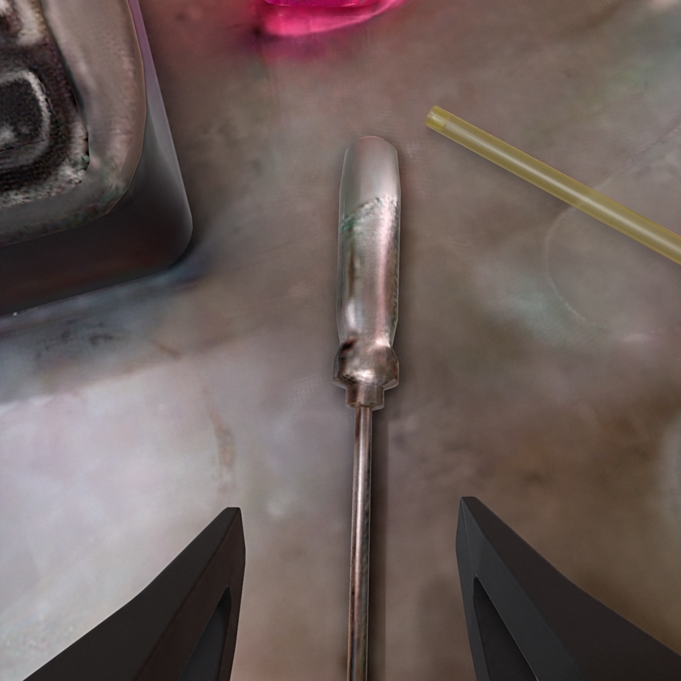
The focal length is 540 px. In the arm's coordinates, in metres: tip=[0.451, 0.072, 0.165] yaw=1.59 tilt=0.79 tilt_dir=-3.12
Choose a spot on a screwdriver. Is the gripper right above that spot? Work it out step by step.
Screwdriver: at (361, 185)
Going straight down, the gripper lands at: (350, 529)
Offset right in the picture ≈ 0.006 m
Offset up in the picture ≈ 0.128 m
Picture right, in the arm's axes = (cos(yaw), sin(yaw)) = (cos(1.59), sin(1.59)) = (-0.019, 1.000)
Picture up, in the arm's axes = (-sin(yaw), cos(yaw)) = (-1.000, -0.019)
Move = offset right × picture right + offset up × picture up = 0.006 × (-0.019, 1.000) + 0.128 × (-1.000, -0.019) = (-0.128, 0.004) m
Goal = tip + move = (0.451, 0.072) + (-0.128, 0.004) = (0.323, 0.076) m
Length of the move = √((-0.128)² + 0.004²) = 0.128 m
Lined up (within 0.02 m)? 0.128 ≥ 0.02, so no
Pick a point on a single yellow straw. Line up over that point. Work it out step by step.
Single yellow straw: at (666, 247)
Going straight down, the gripper lands at: (350, 529)
Offset right in the picture ≈ 0.130 m
Offset up in the picture ≈ 0.107 m
Picture right, in the arm's axes = (cos(yaw), sin(yaw)) = (cos(1.59), sin(1.59)) = (-0.019, 1.000)
Picture up, in the arm's axes = (-sin(yaw), cos(yaw)) = (-1.000, -0.019)
Move = offset right × picture right + offset up × picture up = 0.130 × (-0.019, 1.000) + 0.107 × (-1.000, -0.019) = (-0.109, 0.128) m
Goal = tip + move = (0.451, 0.072) + (-0.109, 0.128) = (0.342, 0.200) m
Length of the move = √((-0.109)² + 0.128²) = 0.168 m
Lined up already (within 0.02 m)? 0.168 ≥ 0.02, so no
